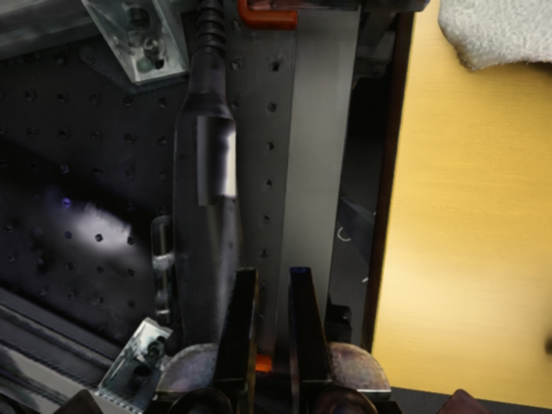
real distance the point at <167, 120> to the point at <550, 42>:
9.2 inches.
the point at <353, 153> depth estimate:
35.4 inches.
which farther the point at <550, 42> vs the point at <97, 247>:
The point at <97, 247>.
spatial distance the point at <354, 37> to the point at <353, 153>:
29.8 inches.
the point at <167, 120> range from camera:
7.2 inches.
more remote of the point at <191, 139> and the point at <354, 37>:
The point at <354, 37>.
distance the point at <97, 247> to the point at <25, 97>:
4.8 inches.
